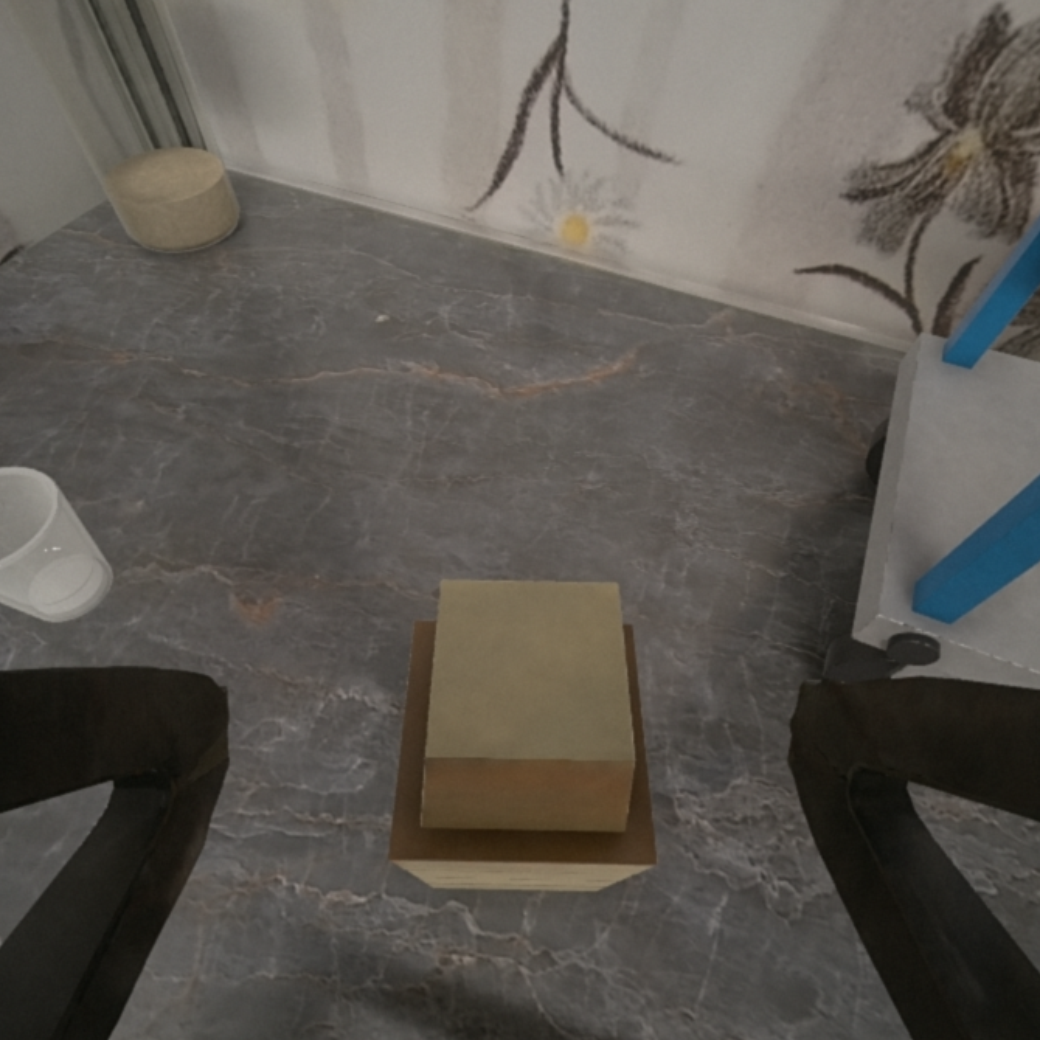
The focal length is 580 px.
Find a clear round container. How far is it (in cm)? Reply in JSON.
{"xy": [100, 87], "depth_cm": 27.8}
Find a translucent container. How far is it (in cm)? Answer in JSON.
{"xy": [42, 544], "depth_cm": 18.8}
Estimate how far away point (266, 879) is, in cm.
17.7
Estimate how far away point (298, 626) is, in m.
0.221
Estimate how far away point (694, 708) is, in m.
0.205
